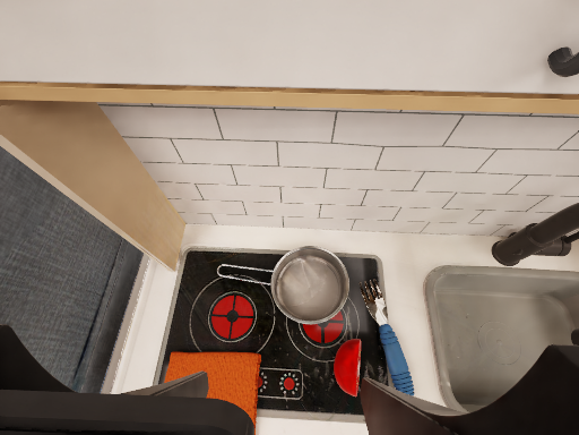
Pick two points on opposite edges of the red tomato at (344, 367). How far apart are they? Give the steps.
Actual size ~ 2.9 cm
Edges: (333, 367), (359, 367)
Apparent size = 359 - 333 = 26 px
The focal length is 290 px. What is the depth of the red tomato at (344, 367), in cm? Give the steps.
Distance from the camera = focal length * actual size / apparent size = 290 * 2.9 / 26 = 32.3 cm
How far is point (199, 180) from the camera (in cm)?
33.2
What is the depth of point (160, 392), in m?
0.10
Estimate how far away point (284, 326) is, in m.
0.37
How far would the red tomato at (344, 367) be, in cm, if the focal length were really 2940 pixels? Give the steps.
Distance from the camera = focal length * actual size / apparent size = 2940 * 2.9 / 26 = 327.9 cm
